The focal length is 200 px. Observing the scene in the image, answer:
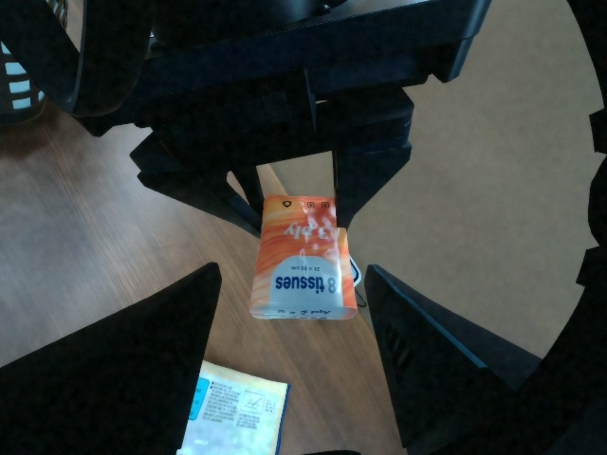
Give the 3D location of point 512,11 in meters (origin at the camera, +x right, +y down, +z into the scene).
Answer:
(0.260, -0.268, 0.247)

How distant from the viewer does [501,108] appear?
276 mm

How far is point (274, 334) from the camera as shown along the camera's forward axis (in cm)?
33.7

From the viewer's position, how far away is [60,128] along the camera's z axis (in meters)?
0.27

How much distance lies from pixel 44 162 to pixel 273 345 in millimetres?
393

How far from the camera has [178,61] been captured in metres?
0.04

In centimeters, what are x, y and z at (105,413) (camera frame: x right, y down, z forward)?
(-4.3, 4.0, 4.3)

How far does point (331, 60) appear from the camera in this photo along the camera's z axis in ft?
0.13

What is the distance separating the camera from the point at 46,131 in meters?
0.26

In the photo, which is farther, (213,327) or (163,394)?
(213,327)

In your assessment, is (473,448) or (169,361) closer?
(473,448)

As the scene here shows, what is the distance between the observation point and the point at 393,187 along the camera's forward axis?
0.39 meters

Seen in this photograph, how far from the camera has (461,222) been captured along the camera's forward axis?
0.34 meters

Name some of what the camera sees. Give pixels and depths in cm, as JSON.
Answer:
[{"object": "orange tissue pack", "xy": [305, 246], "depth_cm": 10.6}]

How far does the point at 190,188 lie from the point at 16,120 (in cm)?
33.5

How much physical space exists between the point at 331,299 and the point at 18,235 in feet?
1.08

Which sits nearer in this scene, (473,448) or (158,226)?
(473,448)

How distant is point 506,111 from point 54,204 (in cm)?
58.9
